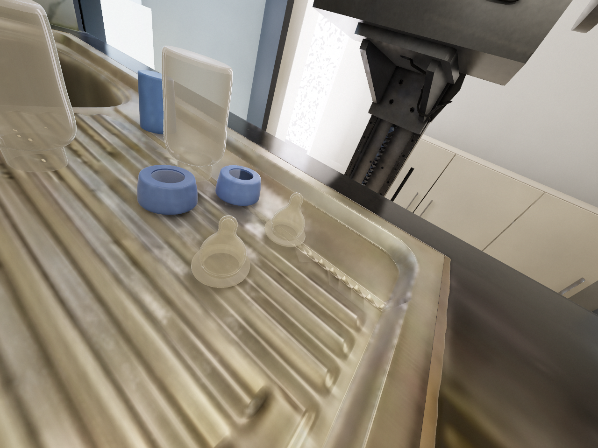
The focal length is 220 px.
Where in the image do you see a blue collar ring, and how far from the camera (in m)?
[237,191], 0.208 m

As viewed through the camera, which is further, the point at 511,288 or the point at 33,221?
the point at 511,288

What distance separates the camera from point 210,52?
5.356 ft

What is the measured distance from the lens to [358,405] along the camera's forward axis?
0.345 ft

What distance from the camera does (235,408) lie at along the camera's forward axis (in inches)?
3.85

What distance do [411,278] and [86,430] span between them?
20.3 centimetres

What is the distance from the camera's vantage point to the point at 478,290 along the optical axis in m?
0.200

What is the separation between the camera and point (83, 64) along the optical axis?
440mm

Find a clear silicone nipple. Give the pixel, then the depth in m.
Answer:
(289, 233), 0.186 m

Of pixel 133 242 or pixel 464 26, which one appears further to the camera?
pixel 464 26

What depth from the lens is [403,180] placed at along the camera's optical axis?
26.76 inches

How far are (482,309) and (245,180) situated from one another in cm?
23.1

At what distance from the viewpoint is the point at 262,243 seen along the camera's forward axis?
186mm

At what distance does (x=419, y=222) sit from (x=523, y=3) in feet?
0.864

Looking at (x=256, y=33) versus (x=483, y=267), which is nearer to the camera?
(x=483, y=267)

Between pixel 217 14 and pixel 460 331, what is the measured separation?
211.1cm

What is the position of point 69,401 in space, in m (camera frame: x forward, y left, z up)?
(0.086, 0.089, -0.069)

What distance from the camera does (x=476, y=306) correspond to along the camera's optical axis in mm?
180

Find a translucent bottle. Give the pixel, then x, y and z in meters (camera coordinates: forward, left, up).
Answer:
(202, 118), at (0.184, 0.081, 0.088)

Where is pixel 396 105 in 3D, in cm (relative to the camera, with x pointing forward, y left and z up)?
(53.4, -23.4, 28.6)
